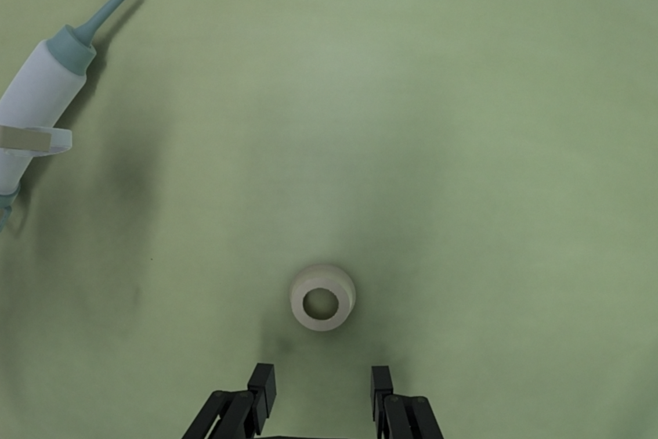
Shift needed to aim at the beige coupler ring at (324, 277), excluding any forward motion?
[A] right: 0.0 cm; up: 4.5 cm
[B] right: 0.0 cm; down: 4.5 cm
[A] right: 0.0 cm; up: 4.5 cm
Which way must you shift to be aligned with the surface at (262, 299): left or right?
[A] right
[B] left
[B] left
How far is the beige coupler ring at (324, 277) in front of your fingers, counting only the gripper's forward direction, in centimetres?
2.5 cm.
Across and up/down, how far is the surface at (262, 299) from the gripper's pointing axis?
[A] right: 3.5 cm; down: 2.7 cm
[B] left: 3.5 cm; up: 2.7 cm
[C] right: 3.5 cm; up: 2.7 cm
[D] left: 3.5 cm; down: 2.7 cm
[B] left: 3.5 cm; up: 2.7 cm
